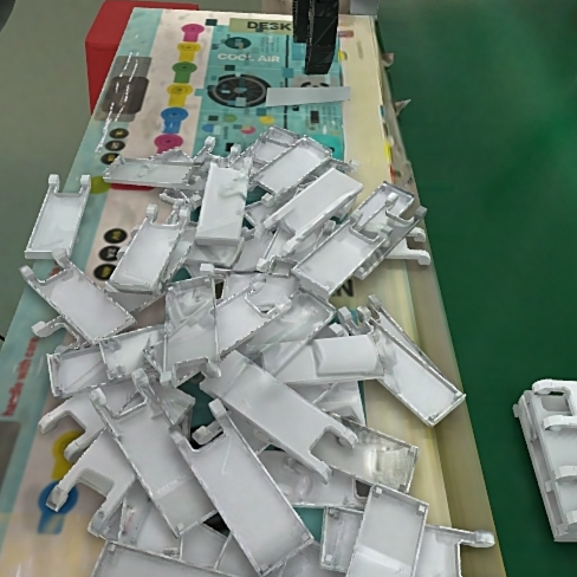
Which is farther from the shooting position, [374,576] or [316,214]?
[316,214]

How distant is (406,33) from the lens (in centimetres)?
90.3

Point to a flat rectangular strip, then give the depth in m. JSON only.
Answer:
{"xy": [285, 93], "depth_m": 0.721}

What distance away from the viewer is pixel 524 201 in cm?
63.8

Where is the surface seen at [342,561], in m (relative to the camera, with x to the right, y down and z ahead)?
(0.032, 0.162, 0.336)

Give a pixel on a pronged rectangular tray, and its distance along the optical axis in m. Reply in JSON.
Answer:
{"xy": [156, 253], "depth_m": 0.488}

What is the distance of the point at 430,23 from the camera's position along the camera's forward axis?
0.93 m

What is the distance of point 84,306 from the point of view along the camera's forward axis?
46.9cm

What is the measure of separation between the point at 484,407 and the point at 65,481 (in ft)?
1.02

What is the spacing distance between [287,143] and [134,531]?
427 mm

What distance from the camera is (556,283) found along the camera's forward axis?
555 mm

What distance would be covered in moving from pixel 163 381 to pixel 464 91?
61.5 centimetres

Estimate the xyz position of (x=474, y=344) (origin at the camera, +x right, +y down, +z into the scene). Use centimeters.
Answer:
(15.9, 4.9, 49.8)

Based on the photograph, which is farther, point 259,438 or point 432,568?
point 259,438

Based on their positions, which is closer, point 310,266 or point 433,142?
point 310,266

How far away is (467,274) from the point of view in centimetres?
55.6

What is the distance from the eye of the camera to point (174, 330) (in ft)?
1.38

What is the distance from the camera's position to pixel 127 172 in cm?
59.7

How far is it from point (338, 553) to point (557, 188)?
49.5cm
